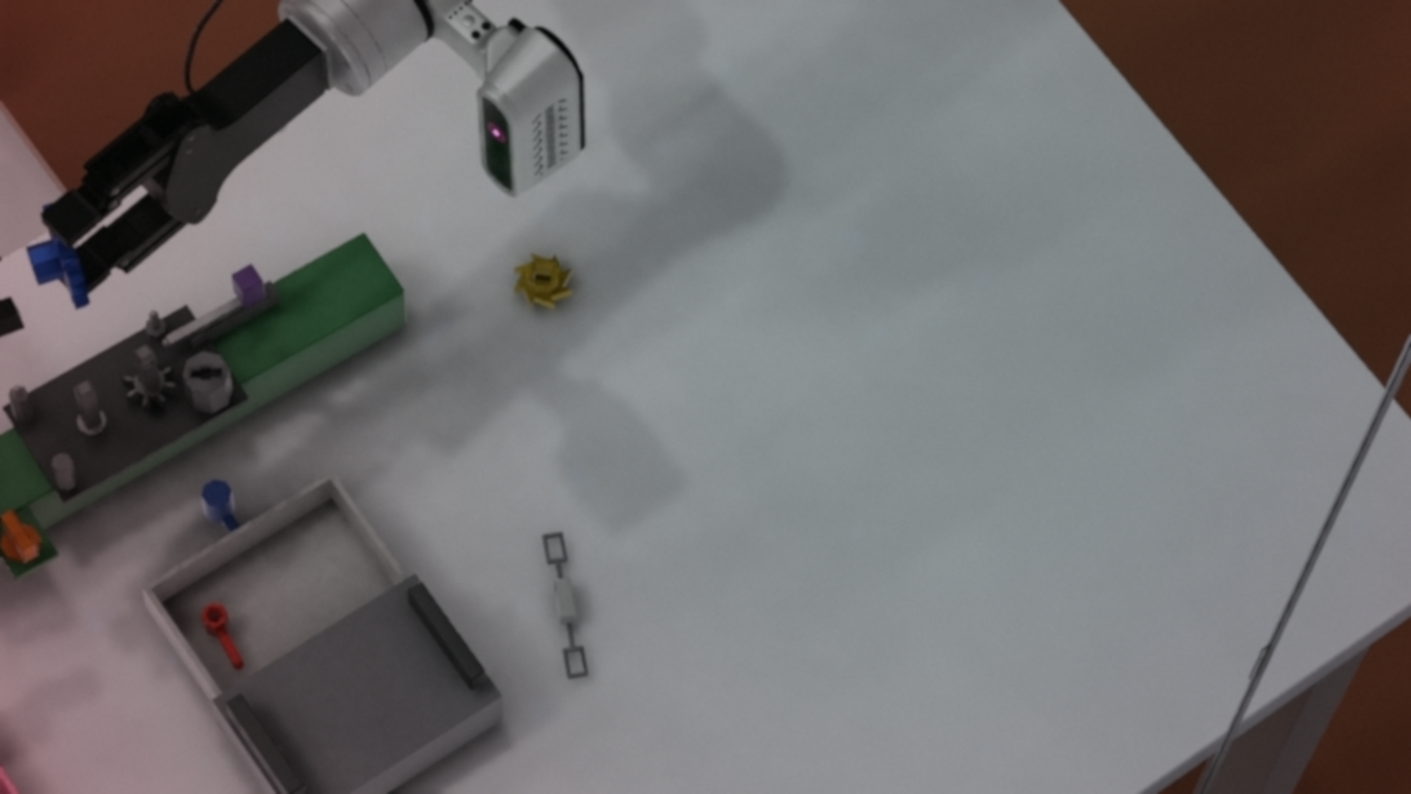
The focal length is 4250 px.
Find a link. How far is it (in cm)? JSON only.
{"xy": [560, 587], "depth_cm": 208.0}
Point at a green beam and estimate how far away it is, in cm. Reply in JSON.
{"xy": [193, 357], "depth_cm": 206.0}
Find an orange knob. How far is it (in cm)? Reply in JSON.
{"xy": [26, 546], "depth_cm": 203.1}
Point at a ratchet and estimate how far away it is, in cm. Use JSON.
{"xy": [528, 287], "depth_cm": 215.1}
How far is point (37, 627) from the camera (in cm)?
207.4
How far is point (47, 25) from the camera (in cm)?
304.4
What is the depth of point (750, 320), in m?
2.157
